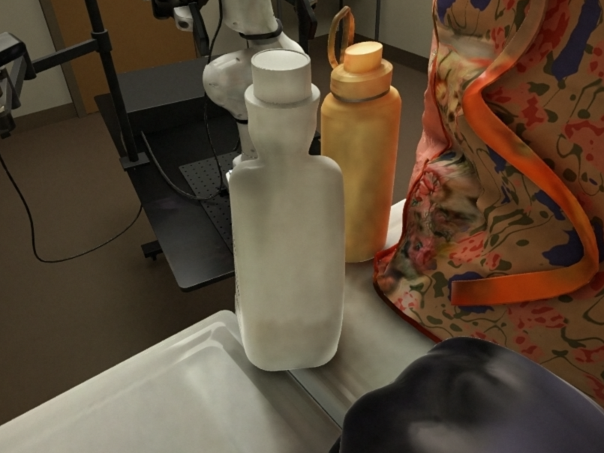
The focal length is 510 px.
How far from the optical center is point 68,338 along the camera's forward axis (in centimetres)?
203.5

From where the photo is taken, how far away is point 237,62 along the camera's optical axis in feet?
3.533

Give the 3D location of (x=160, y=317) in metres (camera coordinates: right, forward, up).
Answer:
(-0.582, 2.104, -0.375)

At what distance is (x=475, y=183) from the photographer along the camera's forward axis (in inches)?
19.63

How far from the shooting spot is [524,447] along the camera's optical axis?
280 mm

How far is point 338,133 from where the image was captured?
1.762ft

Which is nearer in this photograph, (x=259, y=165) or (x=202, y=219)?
(x=259, y=165)

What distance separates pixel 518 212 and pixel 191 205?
3.521 ft

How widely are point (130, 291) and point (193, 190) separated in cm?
98.5

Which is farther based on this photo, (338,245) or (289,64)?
(338,245)

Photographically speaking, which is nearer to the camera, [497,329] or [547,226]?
[547,226]

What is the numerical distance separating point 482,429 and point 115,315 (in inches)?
80.67

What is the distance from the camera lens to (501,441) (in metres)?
0.282

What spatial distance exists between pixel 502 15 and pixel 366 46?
0.141m

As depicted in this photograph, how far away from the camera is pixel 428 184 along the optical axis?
1.774 feet

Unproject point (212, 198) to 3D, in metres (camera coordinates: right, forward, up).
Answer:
(-0.246, 1.405, 0.078)

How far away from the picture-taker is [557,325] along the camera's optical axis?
0.429m
